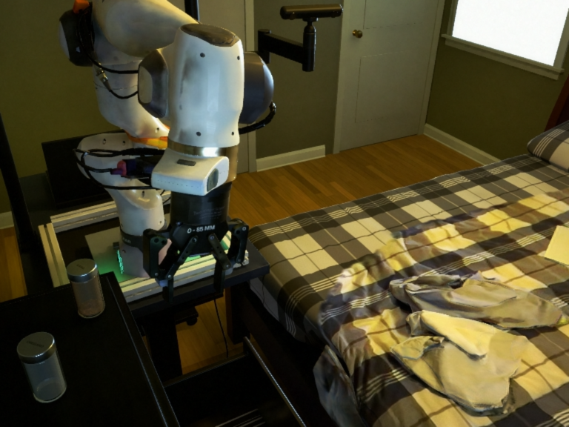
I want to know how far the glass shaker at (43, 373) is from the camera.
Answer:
67 centimeters
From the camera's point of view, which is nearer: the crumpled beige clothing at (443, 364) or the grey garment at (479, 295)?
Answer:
the crumpled beige clothing
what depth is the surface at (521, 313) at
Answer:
166 centimeters
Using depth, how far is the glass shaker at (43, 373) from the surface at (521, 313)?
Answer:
145 centimeters
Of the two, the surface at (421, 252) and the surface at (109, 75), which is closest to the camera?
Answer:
the surface at (109, 75)
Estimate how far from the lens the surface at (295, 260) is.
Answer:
194 centimeters
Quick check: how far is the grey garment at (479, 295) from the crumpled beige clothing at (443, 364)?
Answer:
34 centimeters
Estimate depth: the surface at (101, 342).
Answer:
80 centimeters
